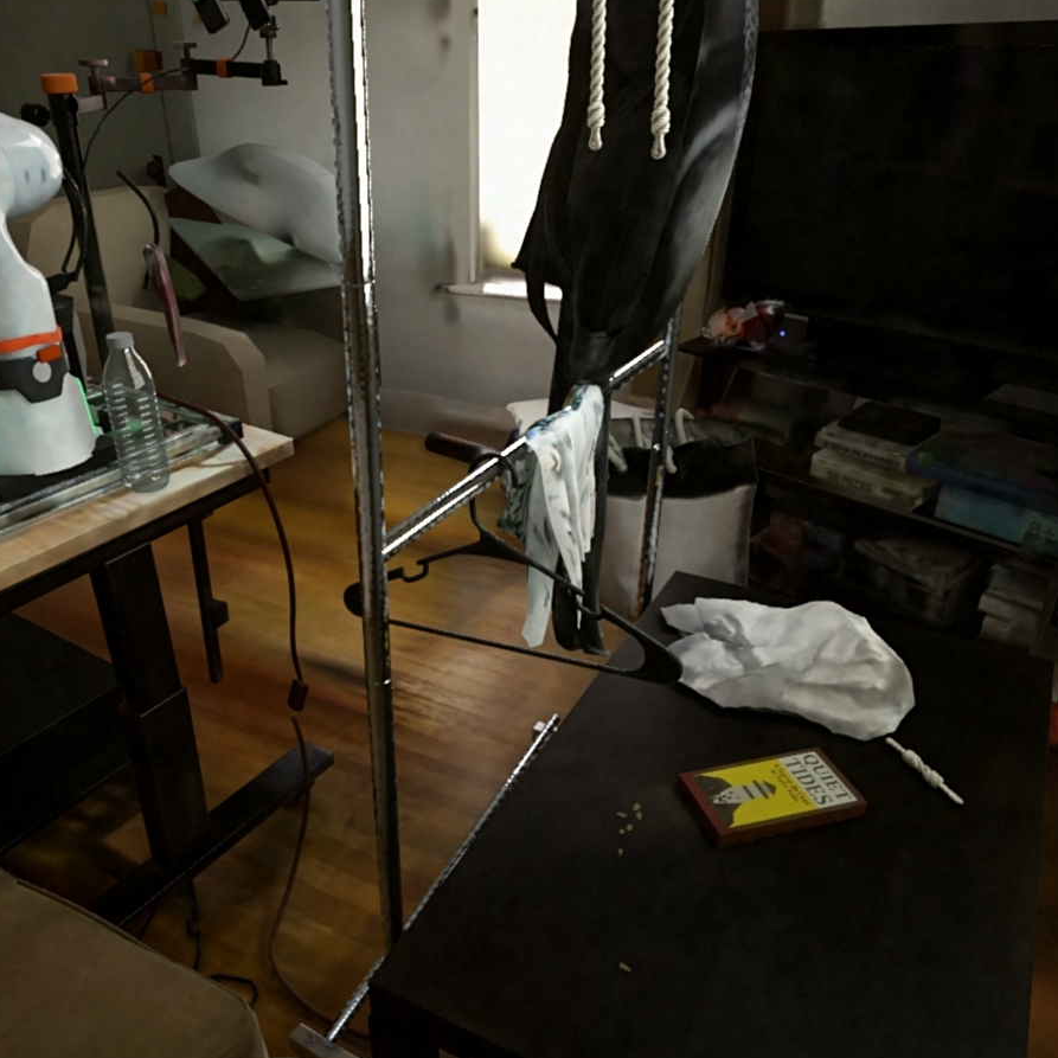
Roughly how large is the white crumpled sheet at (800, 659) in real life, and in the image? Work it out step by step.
Real span ≈ 33.1 cm
Endpoints: (677, 630), (912, 687)
Span in the image = sqrt((912 - 677)^2 + (687 - 630)^2) = 242 px
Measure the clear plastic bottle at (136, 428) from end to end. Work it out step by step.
Real span ≈ 18.3 cm
Endpoints: (120, 348), (150, 492)
Span in the image = sqrt((150 - 120)^2 + (492 - 348)^2) = 147 px
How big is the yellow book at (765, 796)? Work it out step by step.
Real span ≈ 19.3 cm
Endpoints: (694, 811), (848, 780)
Span in the image = sqrt((848 - 694)^2 + (811 - 780)^2) = 157 px
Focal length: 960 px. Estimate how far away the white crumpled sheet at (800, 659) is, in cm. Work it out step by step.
Depth = focal length * real span / span in the image = 960 * 33.1 / 242 = 131.3 cm
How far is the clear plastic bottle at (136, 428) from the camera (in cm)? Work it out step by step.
Depth = focal length * real span / span in the image = 960 * 18.3 / 147 = 119.5 cm
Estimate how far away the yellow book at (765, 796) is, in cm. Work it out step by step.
Depth = focal length * real span / span in the image = 960 * 19.3 / 157 = 118.0 cm
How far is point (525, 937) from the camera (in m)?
0.979
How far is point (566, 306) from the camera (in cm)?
132.4
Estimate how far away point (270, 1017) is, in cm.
140.9
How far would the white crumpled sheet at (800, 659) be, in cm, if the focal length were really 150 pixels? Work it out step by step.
Depth = focal length * real span / span in the image = 150 * 33.1 / 242 = 20.5 cm
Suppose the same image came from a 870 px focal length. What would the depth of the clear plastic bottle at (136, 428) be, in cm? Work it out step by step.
Depth = focal length * real span / span in the image = 870 * 18.3 / 147 = 108.3 cm
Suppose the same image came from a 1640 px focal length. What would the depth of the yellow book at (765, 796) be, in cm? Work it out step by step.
Depth = focal length * real span / span in the image = 1640 * 19.3 / 157 = 201.6 cm
